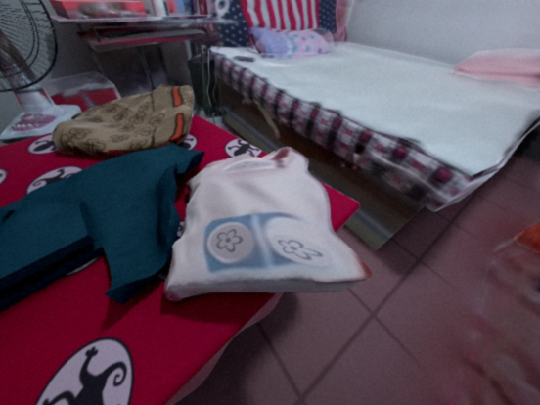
Estimate depth: the blue cylinder at x=188, y=8. Use inches.
=> 43.2 in
Estimate depth: the spot at x=258, y=188. Use inches.
=> 12.7 in
Estimate depth: the teal garment at x=66, y=212. Use inches.
=> 12.5 in
